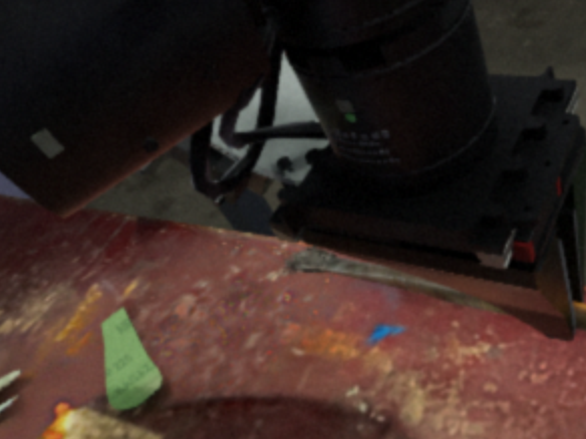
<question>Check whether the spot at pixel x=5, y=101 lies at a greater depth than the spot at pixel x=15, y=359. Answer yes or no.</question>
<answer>no</answer>
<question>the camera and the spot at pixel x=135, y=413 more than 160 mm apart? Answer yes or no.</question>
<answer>yes</answer>
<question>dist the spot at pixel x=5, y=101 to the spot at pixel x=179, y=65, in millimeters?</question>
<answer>32 mm</answer>
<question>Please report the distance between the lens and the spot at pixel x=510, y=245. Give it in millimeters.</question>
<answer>180 mm</answer>
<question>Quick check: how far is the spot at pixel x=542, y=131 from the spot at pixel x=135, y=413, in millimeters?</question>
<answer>307 mm</answer>
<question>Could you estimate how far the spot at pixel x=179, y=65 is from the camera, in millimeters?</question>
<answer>138 mm</answer>
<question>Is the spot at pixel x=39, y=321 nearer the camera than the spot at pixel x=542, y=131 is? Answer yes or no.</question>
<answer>no</answer>
